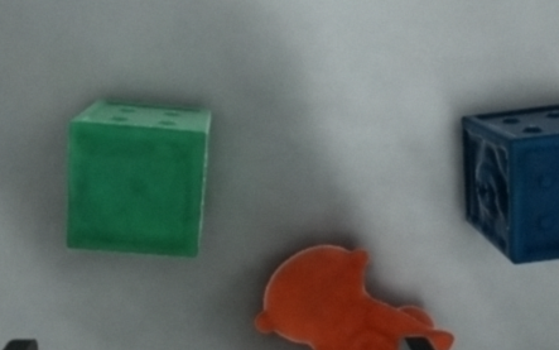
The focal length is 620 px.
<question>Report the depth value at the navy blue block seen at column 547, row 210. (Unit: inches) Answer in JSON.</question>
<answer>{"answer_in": 10.4}</answer>
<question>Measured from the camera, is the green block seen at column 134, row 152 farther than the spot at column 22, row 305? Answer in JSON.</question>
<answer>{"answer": false}</answer>
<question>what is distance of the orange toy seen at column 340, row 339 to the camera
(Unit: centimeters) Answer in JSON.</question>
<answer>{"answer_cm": 29.2}</answer>
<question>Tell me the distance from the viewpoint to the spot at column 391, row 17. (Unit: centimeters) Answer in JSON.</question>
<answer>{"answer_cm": 28.8}</answer>
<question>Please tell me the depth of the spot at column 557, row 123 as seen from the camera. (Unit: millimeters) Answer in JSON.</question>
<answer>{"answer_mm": 277}</answer>
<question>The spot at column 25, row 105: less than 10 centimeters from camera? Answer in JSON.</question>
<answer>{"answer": false}</answer>
